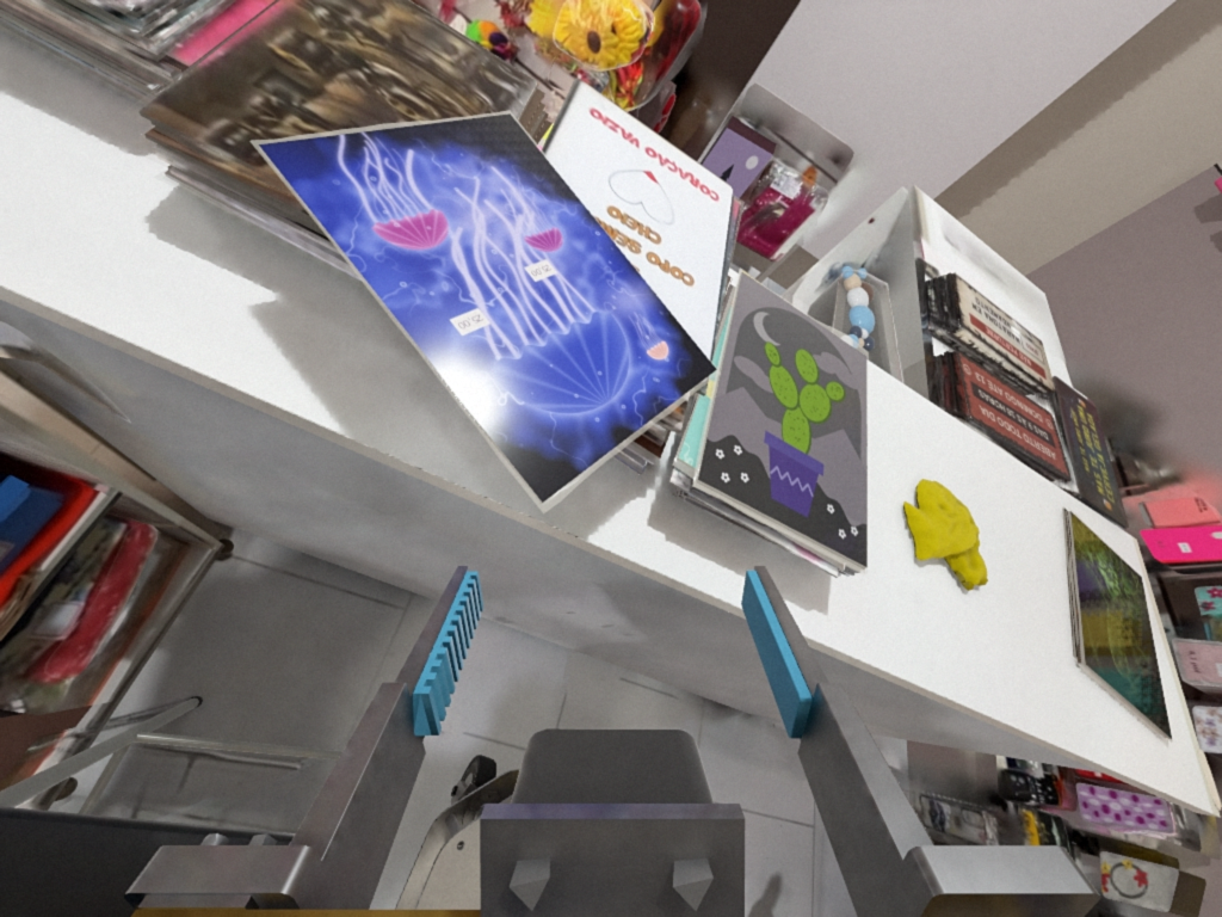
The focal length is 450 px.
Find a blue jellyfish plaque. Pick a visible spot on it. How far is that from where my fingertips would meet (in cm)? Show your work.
Where the fingertips would meet: pixel (611, 588), depth ≈ 15.8 cm
Blue jellyfish plaque: pixel (489, 216), depth ≈ 34.5 cm
Forward = object depth − fingertip depth = 34.5 − 15.8 = 18.7 cm
Right of the fingertips ≈ -9.2 cm
Down from the fingertips ≈ -22.8 cm
Total distance = √(forward² + right² + down²) = √(18.7² + (-9.2)² + (-22.8)²) = 30.9 cm
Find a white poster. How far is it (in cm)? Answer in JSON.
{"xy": [609, 143], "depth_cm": 45.0}
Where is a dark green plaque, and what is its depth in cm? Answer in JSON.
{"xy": [1104, 598], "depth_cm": 74.6}
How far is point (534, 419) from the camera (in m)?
0.299
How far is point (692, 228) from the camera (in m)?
0.458
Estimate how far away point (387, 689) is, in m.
0.106
